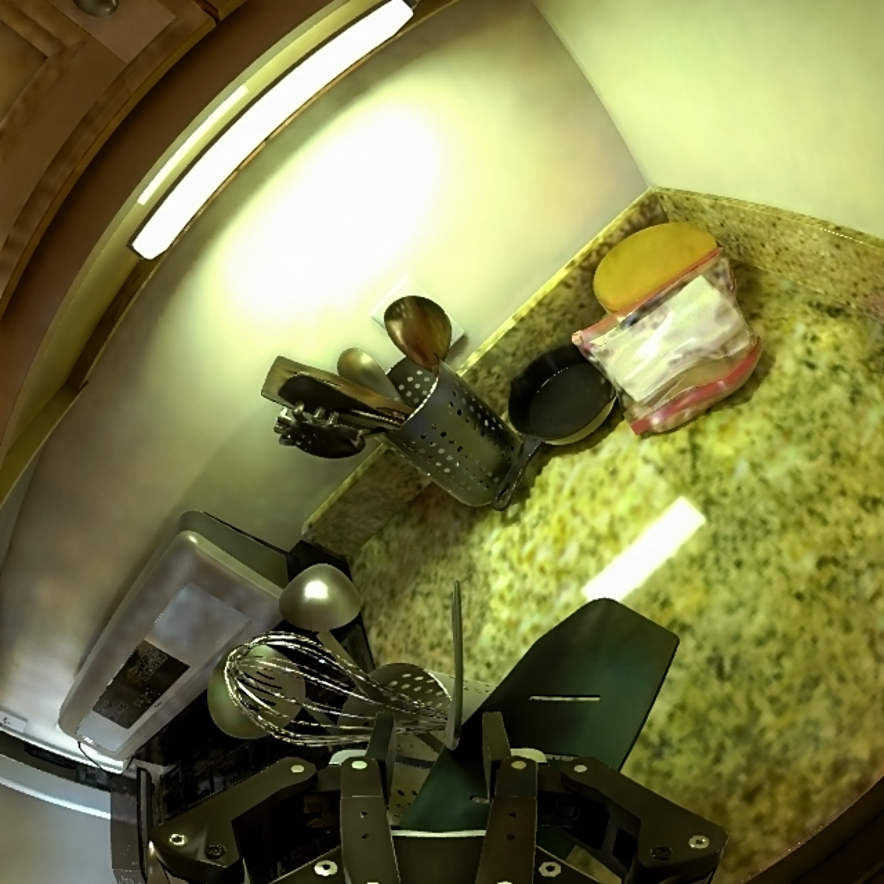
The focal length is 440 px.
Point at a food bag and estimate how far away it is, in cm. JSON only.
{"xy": [677, 358], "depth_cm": 41.5}
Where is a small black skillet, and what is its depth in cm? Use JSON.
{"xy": [555, 379], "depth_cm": 60.6}
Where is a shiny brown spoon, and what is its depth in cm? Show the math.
Pixel: (413, 330)
Opposite edges: (388, 306), (448, 349)
Apparent span = √((448 − 388)² + (349 − 306)²) = 74 px
Actual span ≈ 8.4 cm
Depth = focal length × actual span / apparent span = 440 × 8.4 / 74 = 49.9 cm
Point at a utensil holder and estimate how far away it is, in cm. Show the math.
Pixel: (452, 479)
Opposite edges: (415, 468), (473, 389)
Apparent span = √((473 − 415)² + (468 − 389)²) = 98 px
Actual span ≈ 11.4 cm
Depth = focal length × actual span / apparent span = 440 × 11.4 / 98 = 51.2 cm
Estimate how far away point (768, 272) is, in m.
0.447
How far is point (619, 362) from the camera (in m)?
0.457
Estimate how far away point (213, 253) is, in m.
0.421
